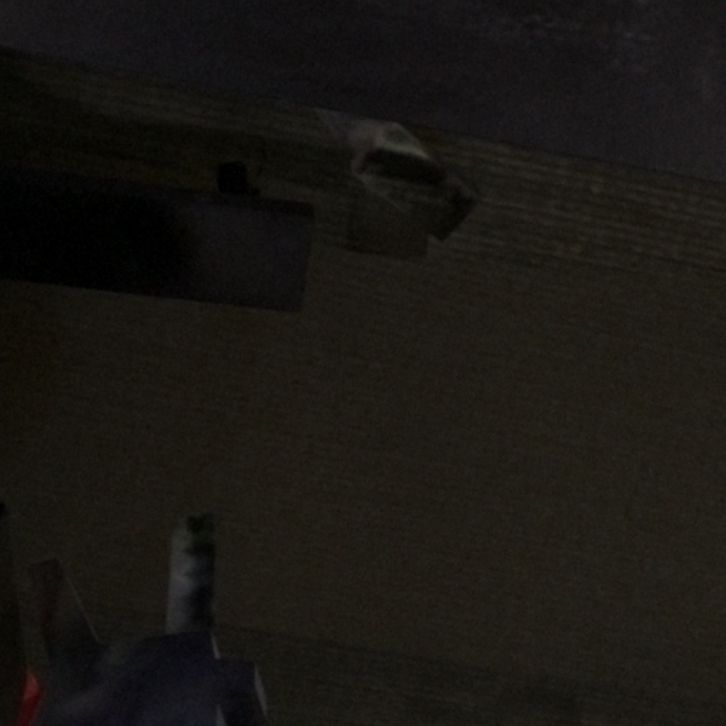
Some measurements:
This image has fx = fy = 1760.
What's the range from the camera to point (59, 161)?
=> That's 1.25 metres.
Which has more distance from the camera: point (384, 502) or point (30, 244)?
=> Farther: point (384, 502)
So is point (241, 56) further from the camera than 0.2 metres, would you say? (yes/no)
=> Yes.
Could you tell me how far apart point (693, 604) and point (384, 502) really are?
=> Roughly 0.29 metres.
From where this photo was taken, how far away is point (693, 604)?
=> It's roughly 1.48 metres from the lens.
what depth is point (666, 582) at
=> 1.46 metres.
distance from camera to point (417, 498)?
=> Maybe 1.41 metres.
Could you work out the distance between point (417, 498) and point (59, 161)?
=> I'd say 0.39 metres.
